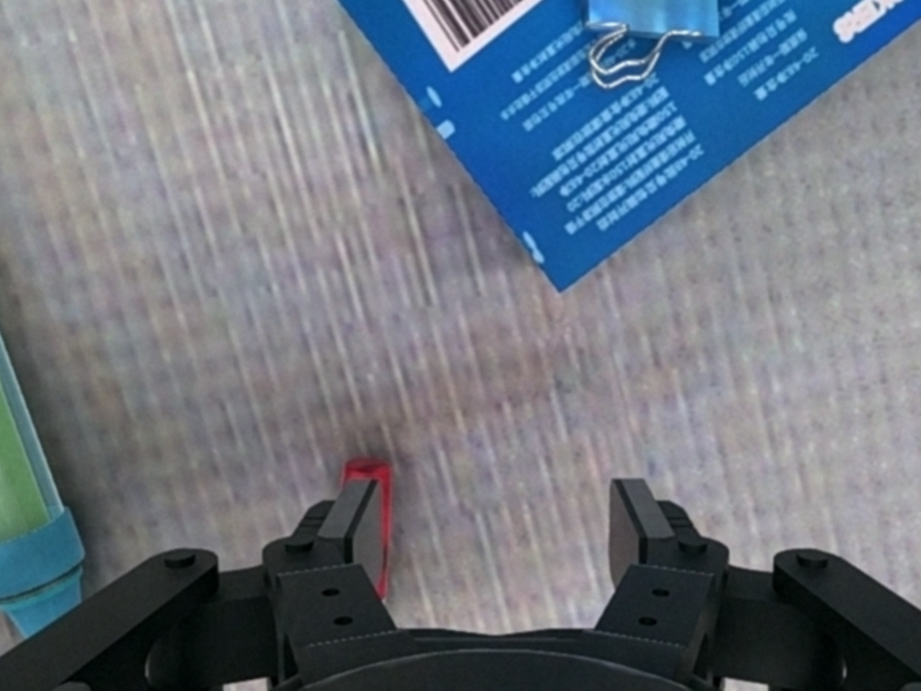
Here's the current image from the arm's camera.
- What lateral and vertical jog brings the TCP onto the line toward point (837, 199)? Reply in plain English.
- Move the gripper 109 millimeters right and 68 millimeters up.
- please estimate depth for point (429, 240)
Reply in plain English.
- 299 millimeters, roughly.
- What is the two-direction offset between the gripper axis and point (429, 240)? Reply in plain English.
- The alignment correction needed for point (429, 240) in the gripper's own frame is 22 millimeters left and 55 millimeters up.
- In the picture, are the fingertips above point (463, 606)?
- Yes.
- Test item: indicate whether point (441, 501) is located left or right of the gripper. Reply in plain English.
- My answer: left.
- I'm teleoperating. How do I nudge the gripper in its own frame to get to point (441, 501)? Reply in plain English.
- Measured from the fingertips in gripper coordinates, point (441, 501) lies 19 millimeters left, 33 millimeters down and 112 millimeters forward.
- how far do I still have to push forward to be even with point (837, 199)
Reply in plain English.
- About 109 millimeters along the axis.
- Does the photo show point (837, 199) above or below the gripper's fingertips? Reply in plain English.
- Point (837, 199) appears above the gripper's fingertips in the photo.
